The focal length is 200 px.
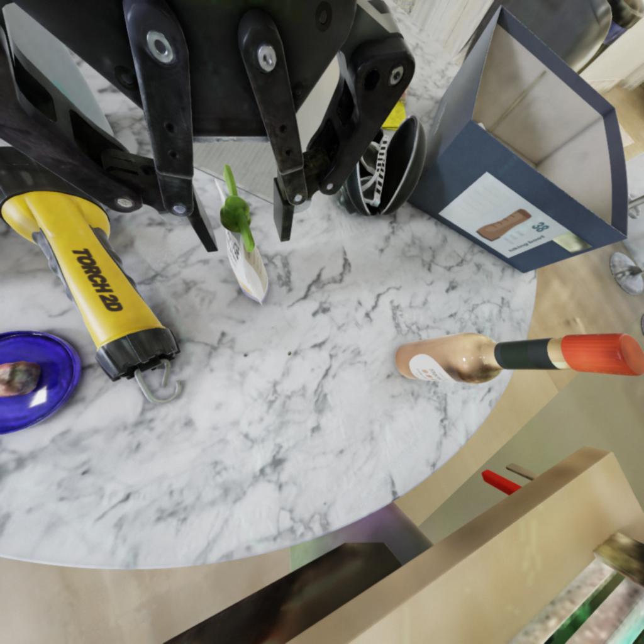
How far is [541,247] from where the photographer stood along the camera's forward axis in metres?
0.315

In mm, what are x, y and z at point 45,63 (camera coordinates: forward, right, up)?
(165, -229, 214)

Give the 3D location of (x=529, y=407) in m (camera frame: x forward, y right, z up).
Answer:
(1.209, 1.262, -0.523)

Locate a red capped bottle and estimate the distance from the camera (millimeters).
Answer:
(490, 356), 162 millimeters

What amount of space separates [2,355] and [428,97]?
745mm

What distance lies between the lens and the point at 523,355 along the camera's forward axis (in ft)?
0.463

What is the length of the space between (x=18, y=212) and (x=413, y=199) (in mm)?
439

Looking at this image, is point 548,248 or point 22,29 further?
point 548,248

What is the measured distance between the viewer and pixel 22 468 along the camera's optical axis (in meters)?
0.167

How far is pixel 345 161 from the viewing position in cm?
9.9

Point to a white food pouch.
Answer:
[240,217]

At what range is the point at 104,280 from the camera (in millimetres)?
167

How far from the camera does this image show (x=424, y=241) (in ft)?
1.075

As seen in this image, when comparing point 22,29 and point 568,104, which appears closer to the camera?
point 22,29

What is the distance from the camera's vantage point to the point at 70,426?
17.9 cm

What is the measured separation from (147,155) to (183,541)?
0.422 meters

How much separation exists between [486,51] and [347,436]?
0.535 meters

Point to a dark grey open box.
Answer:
[528, 211]

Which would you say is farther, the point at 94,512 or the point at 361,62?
the point at 94,512

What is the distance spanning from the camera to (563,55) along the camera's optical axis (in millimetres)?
758
